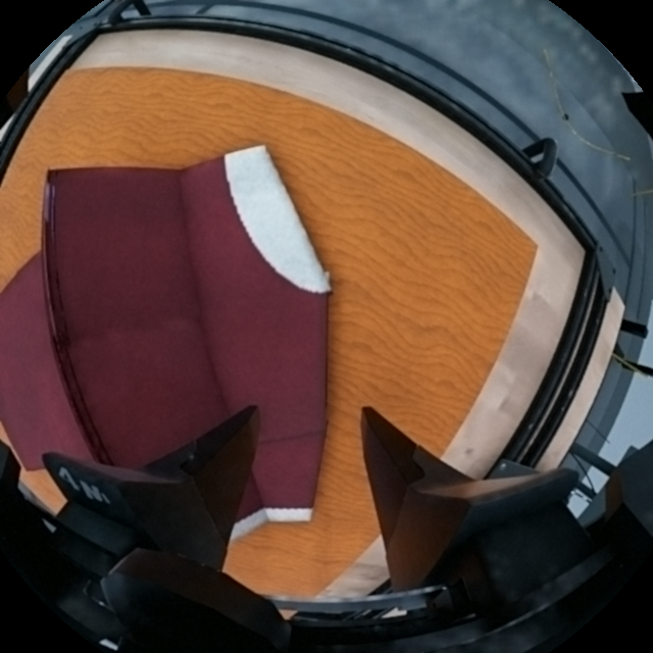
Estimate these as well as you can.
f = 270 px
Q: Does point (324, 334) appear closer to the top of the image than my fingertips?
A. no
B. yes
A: B.
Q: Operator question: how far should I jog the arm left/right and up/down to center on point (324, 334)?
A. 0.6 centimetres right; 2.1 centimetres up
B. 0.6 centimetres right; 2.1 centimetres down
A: A.
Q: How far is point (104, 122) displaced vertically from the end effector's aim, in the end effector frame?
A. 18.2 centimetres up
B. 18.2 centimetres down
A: A.
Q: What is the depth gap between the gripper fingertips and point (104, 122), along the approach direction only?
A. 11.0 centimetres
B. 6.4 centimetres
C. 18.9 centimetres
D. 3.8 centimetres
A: B.
